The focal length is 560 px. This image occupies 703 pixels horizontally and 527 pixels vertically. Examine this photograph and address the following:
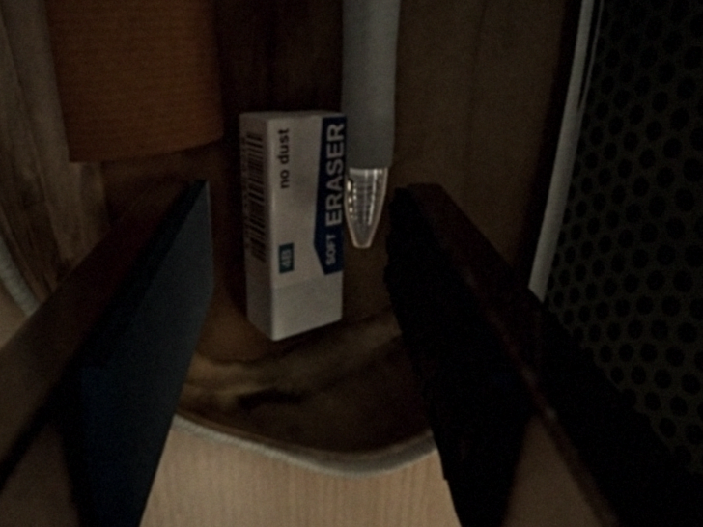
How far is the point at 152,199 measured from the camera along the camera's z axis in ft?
0.263

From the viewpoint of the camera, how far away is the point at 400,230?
82 millimetres

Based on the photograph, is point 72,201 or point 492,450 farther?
point 72,201

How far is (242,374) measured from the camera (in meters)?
0.115

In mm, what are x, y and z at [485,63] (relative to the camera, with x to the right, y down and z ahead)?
(30, -46, 128)

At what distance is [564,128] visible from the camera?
0.377ft

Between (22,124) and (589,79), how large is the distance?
0.342 ft

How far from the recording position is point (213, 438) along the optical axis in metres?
0.096

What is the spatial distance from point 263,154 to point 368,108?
2.4 cm

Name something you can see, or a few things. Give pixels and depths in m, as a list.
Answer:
- clear grey pen (376,29): 0.101 m

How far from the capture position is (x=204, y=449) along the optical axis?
0.121 m

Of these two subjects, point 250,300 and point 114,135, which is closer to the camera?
point 114,135

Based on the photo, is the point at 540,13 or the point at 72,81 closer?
the point at 72,81

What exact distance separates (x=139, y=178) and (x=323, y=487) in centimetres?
9.8

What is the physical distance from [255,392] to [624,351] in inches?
2.89

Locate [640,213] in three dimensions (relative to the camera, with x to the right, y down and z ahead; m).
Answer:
(0.048, -0.008, 0.096)

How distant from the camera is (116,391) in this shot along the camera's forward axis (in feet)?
0.149

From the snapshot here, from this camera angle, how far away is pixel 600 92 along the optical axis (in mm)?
107
